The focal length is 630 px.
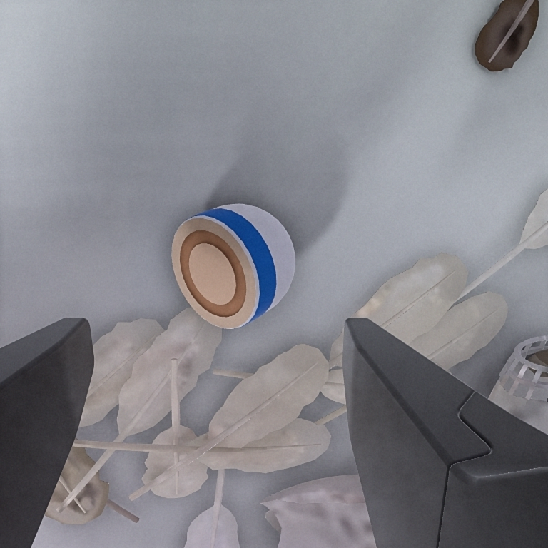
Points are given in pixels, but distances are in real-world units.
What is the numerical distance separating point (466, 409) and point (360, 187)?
0.093 meters

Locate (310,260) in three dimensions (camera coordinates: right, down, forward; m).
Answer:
(0.010, -0.004, 0.163)

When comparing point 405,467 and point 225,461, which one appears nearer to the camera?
point 405,467

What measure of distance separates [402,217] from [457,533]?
112 millimetres

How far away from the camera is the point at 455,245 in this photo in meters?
0.170

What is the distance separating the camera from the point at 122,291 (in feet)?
0.508

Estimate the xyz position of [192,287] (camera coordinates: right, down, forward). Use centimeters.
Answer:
(-1.9, 0.3, 14.5)

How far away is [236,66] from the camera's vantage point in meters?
0.144

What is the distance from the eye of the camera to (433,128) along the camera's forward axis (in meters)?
0.159

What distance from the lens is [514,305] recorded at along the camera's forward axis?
180 millimetres

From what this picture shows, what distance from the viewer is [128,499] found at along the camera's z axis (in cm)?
17.3

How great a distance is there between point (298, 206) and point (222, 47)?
42mm

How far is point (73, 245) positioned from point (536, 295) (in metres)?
0.128

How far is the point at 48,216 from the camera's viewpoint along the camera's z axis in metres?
0.146

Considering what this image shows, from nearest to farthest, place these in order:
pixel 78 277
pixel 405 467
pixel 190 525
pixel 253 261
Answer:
1. pixel 405 467
2. pixel 253 261
3. pixel 78 277
4. pixel 190 525

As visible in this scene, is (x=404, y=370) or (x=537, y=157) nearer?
(x=404, y=370)

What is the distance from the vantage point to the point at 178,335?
0.511 feet
